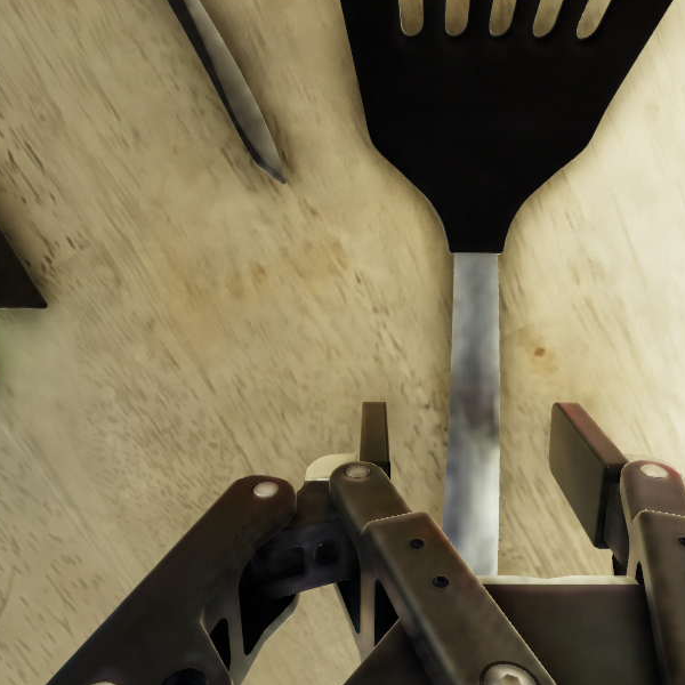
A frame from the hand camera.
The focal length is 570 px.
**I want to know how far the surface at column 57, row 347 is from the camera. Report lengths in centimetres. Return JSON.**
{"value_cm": 18.6}

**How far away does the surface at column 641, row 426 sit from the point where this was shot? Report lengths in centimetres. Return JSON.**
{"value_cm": 18.1}

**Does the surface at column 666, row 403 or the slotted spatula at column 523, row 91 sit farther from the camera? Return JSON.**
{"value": "surface at column 666, row 403"}

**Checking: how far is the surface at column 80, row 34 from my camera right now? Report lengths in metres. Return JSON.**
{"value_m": 0.161}

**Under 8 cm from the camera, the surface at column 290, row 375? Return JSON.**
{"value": false}

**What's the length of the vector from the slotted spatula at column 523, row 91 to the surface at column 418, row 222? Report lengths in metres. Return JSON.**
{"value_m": 0.045}

